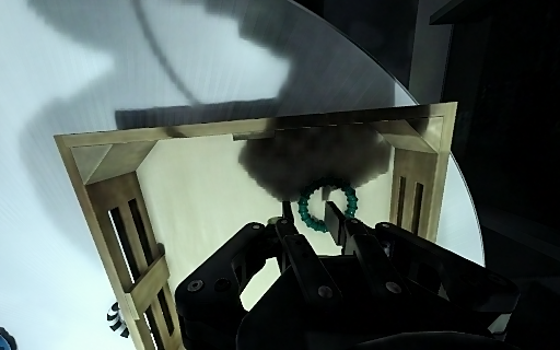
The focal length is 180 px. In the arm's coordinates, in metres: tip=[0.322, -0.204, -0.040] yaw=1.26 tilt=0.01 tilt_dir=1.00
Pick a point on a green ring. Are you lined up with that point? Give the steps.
Green ring: at (306, 191)
Going straight down, the gripper lands at: (304, 201)
Error right in the picture ≈ 0.002 m
Error up in the picture ≈ 0.011 m
Picture right, in the arm's axes = (cos(yaw), sin(yaw)) = (cos(1.26), sin(1.26)) = (0.306, 0.952)
Picture up, in the arm's axes = (-sin(yaw), cos(yaw)) = (-0.952, 0.306)
Move = error right * picture right + error up * picture up = 0.002 * (0.306, 0.952) + 0.011 * (-0.952, 0.306) = (-0.010, 0.005) m
New position = tip + move = (0.322, -0.204) + (-0.010, 0.005) = (0.312, -0.199) m
Length of the move = sqrt((-0.010)^2 + 0.005^2) = 0.011 m
Lined up (within 0.02 m)? 0.011 < 0.02, so yes
